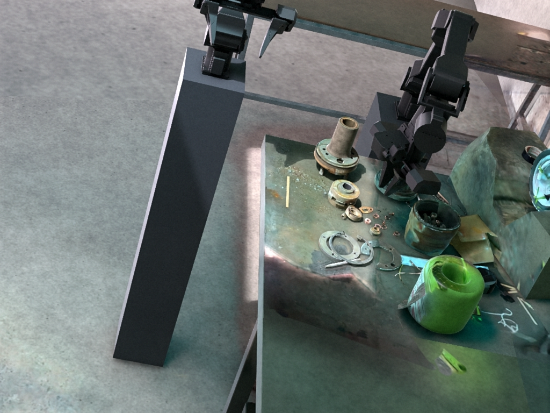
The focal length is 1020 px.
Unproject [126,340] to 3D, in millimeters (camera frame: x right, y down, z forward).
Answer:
(-401, 362, 2755)

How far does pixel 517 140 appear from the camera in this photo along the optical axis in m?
2.134

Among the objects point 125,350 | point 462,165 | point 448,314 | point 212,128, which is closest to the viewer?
point 448,314

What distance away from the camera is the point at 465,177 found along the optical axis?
2.147 meters

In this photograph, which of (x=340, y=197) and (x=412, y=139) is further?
(x=340, y=197)

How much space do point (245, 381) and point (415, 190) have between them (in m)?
0.779

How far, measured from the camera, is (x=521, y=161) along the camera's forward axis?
2.073 m

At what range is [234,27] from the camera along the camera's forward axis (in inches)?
86.14

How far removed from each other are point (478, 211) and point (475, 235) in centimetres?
9.8

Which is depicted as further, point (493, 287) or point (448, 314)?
point (493, 287)

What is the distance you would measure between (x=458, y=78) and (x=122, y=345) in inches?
53.09

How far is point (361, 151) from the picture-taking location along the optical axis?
2.450 meters

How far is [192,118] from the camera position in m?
2.303

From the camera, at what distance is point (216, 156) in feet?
7.777

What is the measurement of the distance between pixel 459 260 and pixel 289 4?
1.935m

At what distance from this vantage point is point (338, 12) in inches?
142.46

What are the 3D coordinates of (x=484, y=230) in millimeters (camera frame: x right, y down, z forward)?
(415, 48, 2023)
